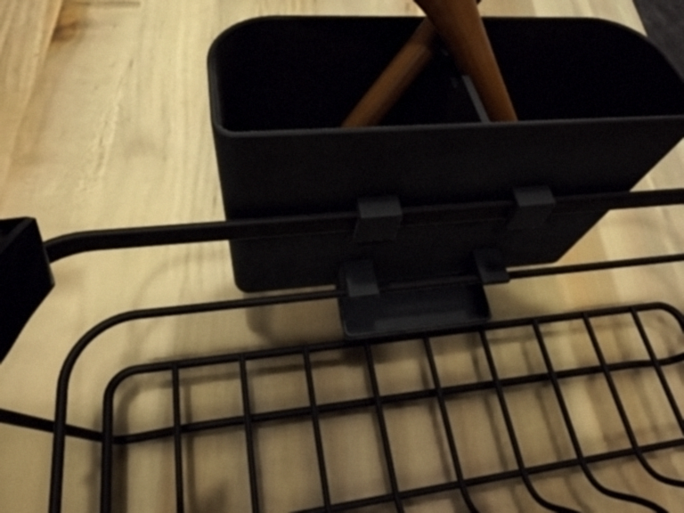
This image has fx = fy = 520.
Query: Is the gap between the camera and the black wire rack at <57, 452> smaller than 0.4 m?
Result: Yes
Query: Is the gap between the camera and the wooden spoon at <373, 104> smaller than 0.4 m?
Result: Yes
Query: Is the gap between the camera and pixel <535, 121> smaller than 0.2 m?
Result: Yes
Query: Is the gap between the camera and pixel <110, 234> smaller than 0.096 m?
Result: No
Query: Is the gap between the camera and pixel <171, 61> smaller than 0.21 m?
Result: No
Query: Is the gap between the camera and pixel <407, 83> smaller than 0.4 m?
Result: Yes
